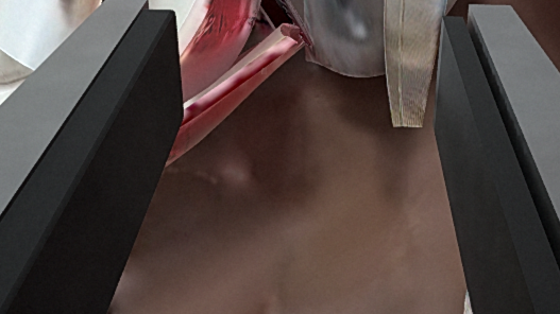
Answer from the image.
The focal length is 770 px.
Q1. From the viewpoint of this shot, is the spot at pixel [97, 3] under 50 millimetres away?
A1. No

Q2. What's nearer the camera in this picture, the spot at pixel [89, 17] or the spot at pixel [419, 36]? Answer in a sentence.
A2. The closer one is the spot at pixel [89, 17].

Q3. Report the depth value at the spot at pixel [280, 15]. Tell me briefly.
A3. Approximately 212 millimetres.

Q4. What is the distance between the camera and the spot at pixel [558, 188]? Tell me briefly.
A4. 46 millimetres, roughly.

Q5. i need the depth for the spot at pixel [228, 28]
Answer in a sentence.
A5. I'd say 167 millimetres.

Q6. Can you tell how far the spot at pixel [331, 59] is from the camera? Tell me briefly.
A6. Maybe 187 millimetres.

